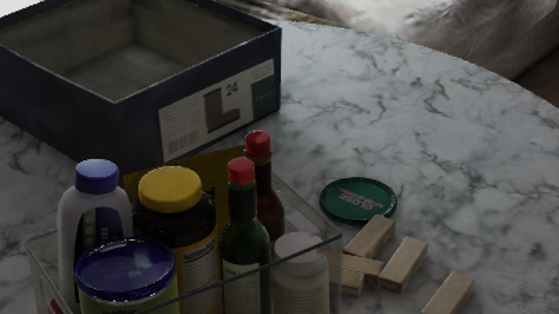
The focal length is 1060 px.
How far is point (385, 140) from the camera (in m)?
1.311
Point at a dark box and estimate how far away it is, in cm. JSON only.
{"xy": [179, 64], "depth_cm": 151.2}
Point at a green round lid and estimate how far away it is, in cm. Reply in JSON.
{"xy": [336, 199], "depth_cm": 119.6}
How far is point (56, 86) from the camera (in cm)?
126.3
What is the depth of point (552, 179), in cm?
122.0
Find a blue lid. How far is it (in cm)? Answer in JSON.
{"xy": [139, 260], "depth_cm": 90.7}
